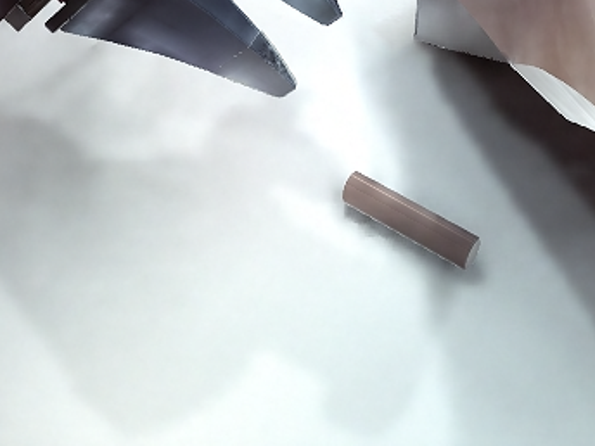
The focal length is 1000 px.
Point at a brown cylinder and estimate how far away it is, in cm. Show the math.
Location: (384, 211)
Endpoints: (346, 183), (475, 255)
Span in pixels = sqrt((475 - 346)**2 + (255 - 183)**2) = 148 px
True span ~ 5.8 cm
Depth = focal length * true span / span in pixels = 1000 * 5.8 / 148 = 39.2 cm
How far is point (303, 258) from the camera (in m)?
0.39
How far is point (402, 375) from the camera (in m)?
0.36
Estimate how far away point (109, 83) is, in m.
0.46
